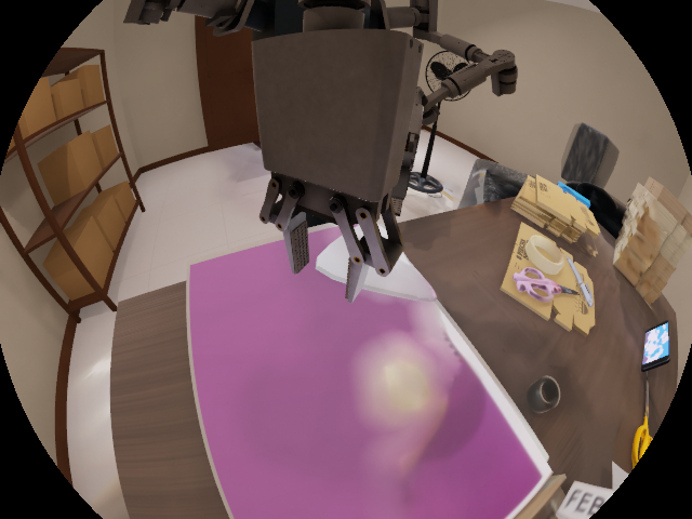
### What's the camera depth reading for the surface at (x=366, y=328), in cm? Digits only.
23.1

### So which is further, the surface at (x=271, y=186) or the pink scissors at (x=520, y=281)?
pink scissors at (x=520, y=281)

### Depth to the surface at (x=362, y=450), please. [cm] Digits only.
14.8

